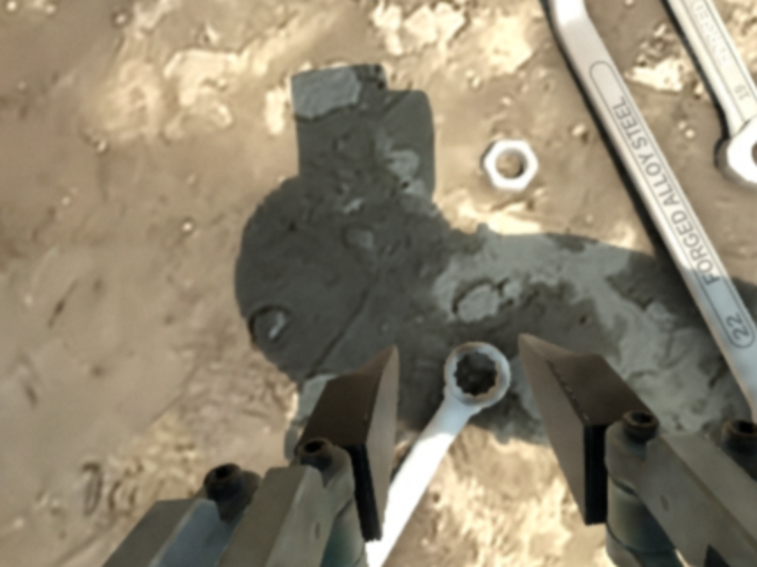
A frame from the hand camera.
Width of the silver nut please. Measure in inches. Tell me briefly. Close to 0.9 inches.
